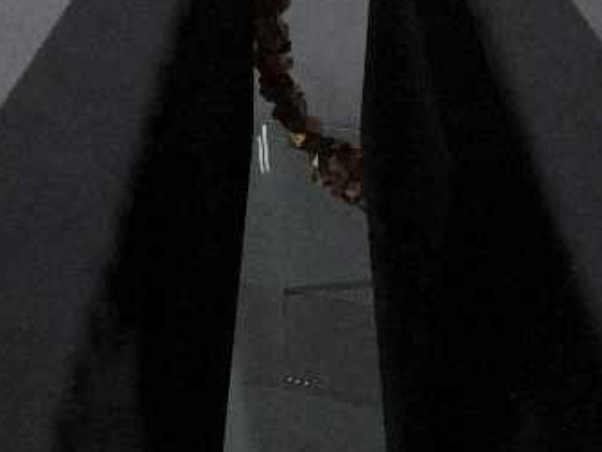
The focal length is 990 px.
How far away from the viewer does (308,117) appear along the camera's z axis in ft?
0.313

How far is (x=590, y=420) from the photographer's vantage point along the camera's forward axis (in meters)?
0.032

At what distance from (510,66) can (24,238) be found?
0.025 meters

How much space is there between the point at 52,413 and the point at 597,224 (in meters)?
0.020

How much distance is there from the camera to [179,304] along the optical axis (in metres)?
0.043

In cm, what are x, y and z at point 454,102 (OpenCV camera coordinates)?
(0.7, -0.6, 4.6)

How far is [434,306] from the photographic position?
0.046 m

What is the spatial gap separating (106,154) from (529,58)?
0.070ft

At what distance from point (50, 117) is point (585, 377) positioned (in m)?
0.024

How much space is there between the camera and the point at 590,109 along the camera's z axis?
44 mm

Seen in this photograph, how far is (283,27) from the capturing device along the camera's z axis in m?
0.088

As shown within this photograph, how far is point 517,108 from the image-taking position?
4.4 cm

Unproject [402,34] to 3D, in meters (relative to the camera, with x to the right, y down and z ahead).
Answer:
(0.006, -0.012, 0.062)

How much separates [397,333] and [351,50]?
0.107 m

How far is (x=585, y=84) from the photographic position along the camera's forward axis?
0.046 m

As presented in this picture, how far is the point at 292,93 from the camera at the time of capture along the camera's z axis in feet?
0.302

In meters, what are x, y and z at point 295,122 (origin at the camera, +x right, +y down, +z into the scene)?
(0.000, -0.010, 0.093)

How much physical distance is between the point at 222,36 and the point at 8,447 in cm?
3.0
